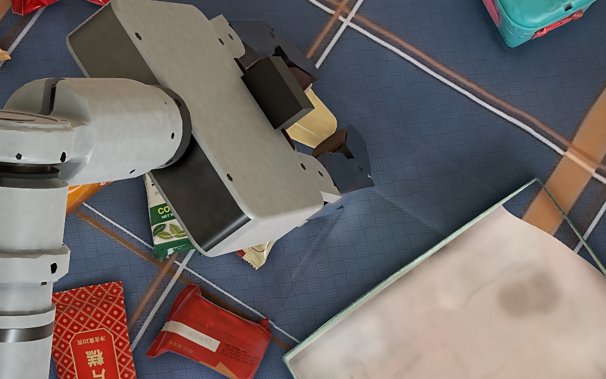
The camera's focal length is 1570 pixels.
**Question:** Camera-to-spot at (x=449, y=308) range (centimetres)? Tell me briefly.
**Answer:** Close to 116.5 centimeters.

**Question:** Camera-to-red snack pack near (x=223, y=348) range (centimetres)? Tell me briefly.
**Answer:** Close to 114.6 centimeters.

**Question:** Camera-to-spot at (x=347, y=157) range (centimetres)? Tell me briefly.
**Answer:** Close to 108.9 centimeters.

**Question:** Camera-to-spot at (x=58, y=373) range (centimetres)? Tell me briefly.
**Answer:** Close to 115.6 centimeters.

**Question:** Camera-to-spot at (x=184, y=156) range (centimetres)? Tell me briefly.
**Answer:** Close to 87.0 centimeters.

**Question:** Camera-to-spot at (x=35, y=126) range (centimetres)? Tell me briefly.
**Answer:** Close to 69.8 centimeters.

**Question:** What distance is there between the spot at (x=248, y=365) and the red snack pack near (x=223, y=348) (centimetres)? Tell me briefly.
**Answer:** Looks like 2.2 centimeters.

